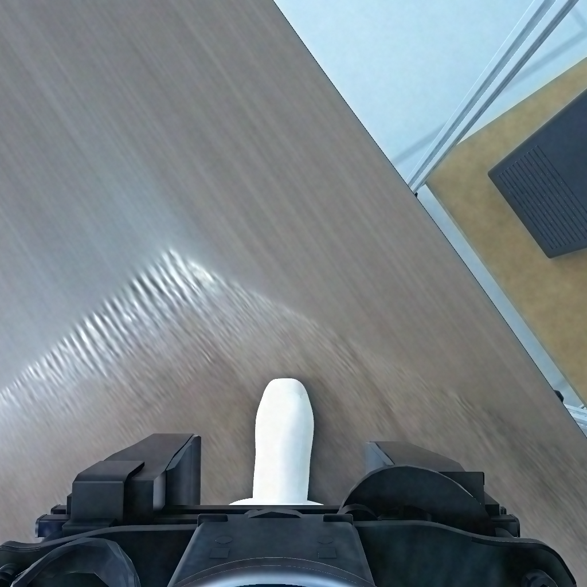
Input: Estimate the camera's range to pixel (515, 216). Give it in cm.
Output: The camera is 77.8 cm from pixel (515, 216).
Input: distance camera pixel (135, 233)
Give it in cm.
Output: It's roughly 22.5 cm from the lens.
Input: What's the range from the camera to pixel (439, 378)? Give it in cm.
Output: I'd say 21.9 cm.
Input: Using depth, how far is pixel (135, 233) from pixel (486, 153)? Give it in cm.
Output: It's about 69.1 cm.
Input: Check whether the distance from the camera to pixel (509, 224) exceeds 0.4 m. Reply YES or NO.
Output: YES.
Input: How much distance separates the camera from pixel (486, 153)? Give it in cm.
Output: It's about 78.5 cm away.
